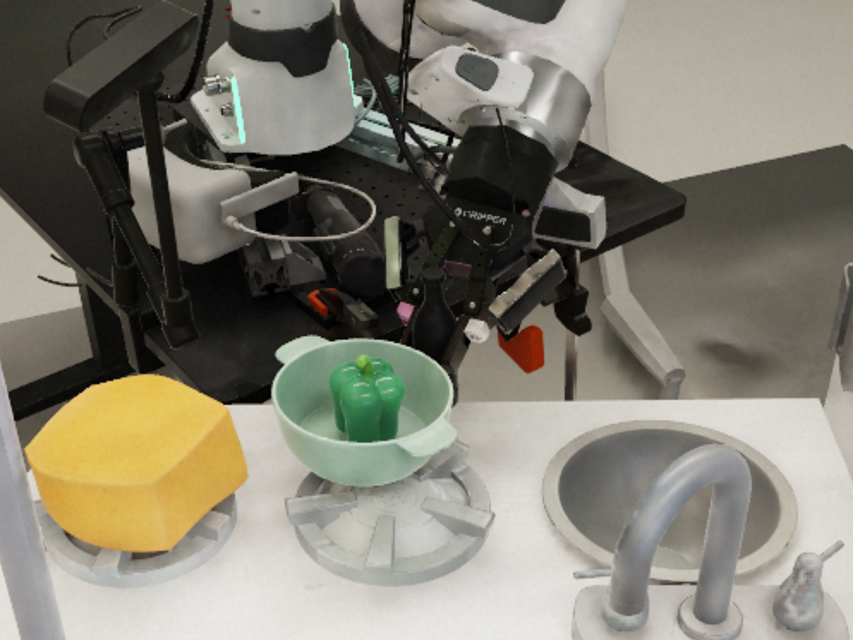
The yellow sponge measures 12.7 cm across.
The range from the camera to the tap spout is 66.3 cm.
